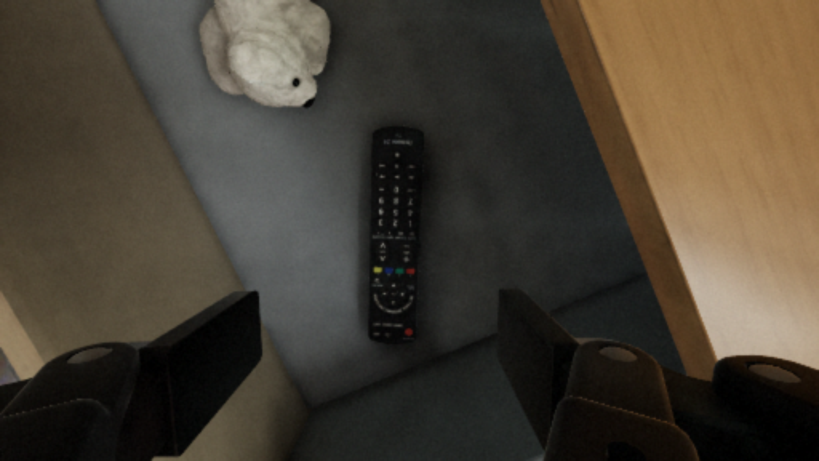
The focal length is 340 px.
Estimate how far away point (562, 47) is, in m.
0.13
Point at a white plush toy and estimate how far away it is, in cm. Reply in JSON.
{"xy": [263, 36], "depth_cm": 27.4}
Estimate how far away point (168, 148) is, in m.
0.35
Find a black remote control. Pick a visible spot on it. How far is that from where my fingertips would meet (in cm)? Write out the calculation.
Where the fingertips would meet: at (381, 314), depth ≈ 10.7 cm
Black remote control: at (397, 308), depth ≈ 34.2 cm
Forward = object depth − fingertip depth = 34.2 − 10.7 = 23.5 cm
Right of the fingertips ≈ -0.3 cm
Down from the fingertips ≈ 5.1 cm
Distance = √(forward² + right² + down²) = √(23.5² + (-0.3)² + 5.1²) = 24.0 cm
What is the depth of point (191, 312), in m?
0.29
